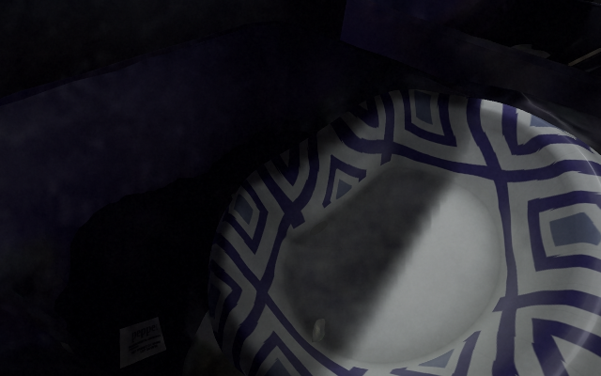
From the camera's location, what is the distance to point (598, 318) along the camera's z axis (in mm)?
70

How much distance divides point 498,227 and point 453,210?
0.80 inches

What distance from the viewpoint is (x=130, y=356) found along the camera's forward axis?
8.02 inches

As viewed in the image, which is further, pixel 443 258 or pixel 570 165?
pixel 443 258

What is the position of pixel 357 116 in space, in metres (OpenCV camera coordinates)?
(0.030, -0.038, 0.158)

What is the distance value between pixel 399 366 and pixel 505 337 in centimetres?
3.8

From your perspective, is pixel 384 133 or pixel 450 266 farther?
pixel 384 133

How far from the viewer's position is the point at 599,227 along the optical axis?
8.1 centimetres

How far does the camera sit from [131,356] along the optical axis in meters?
0.204

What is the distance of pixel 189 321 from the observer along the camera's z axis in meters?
0.222

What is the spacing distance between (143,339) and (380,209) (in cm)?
18.8

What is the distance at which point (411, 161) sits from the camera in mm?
161

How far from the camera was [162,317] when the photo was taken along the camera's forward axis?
8.79 inches

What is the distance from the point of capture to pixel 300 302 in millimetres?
143

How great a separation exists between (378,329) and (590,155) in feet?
0.313

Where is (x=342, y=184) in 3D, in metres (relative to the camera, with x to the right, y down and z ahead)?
(0.023, -0.002, 0.161)

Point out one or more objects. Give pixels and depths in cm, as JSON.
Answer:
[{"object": "small white packet", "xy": [138, 345], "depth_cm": 20.7}]

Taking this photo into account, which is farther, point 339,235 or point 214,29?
point 214,29
